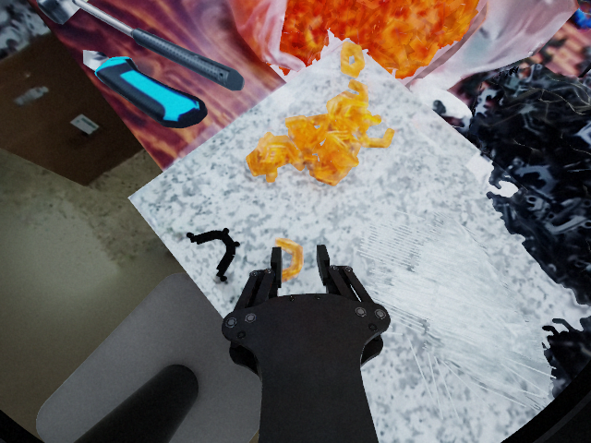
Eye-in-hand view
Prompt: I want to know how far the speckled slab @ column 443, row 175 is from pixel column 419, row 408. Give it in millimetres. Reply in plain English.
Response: The direct distance between the speckled slab @ column 443, row 175 and pixel column 419, row 408 works out to 216 millimetres.

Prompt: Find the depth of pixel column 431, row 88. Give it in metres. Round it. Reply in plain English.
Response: In this image, the depth of pixel column 431, row 88 is roughly 0.26 metres.

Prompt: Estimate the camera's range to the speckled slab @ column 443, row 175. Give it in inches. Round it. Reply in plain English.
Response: The distance between the lens and the speckled slab @ column 443, row 175 is 9 inches.

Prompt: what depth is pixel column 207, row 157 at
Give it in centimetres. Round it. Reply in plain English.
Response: Pixel column 207, row 157 sits 22 centimetres from the camera.

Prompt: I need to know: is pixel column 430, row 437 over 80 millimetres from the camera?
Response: yep

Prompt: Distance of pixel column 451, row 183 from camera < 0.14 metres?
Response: nope

